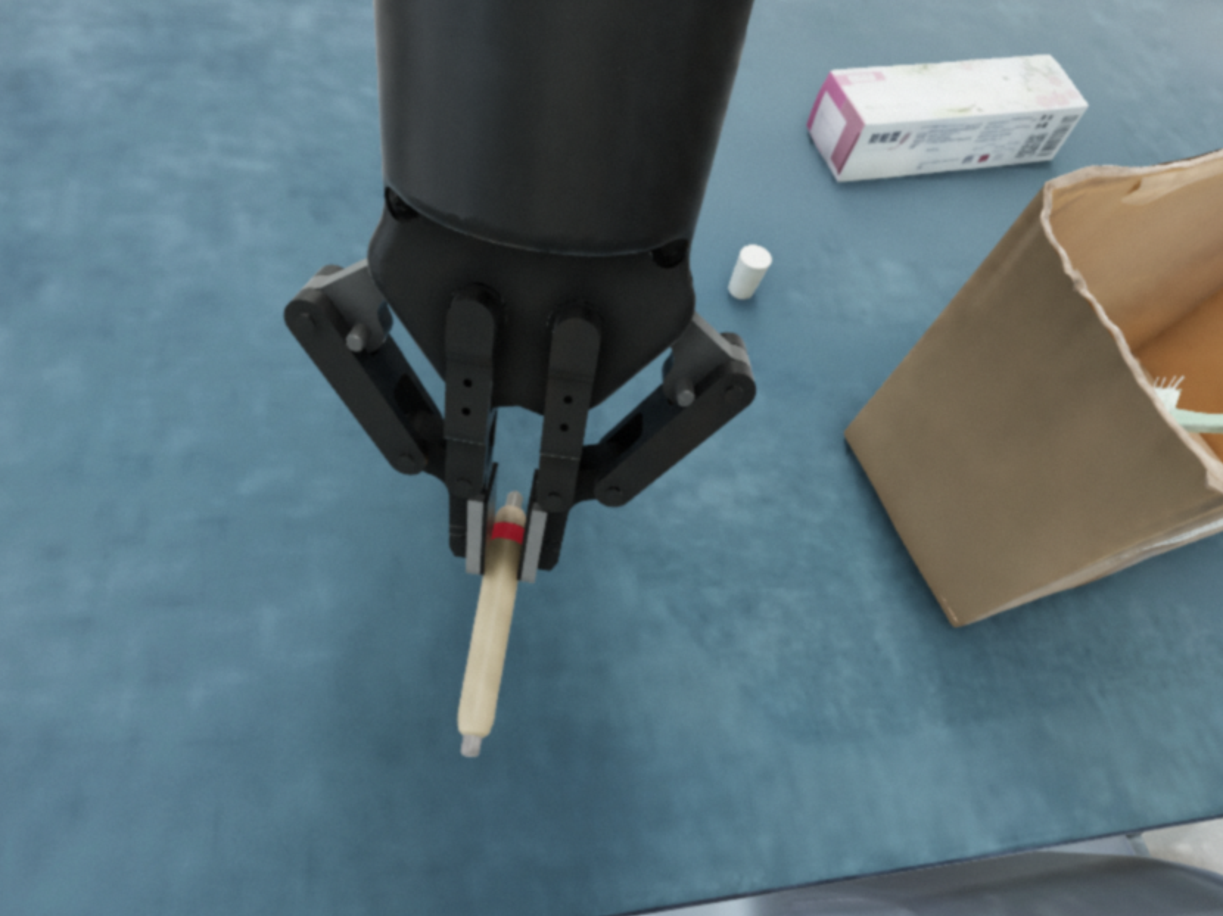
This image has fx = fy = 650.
From end to end, how long is the white long carton near 957,133?

It measures roughly 202 mm.

how far the white long carton near 957,133 from the beige pen-like stick near 500,557

roughly 486 mm

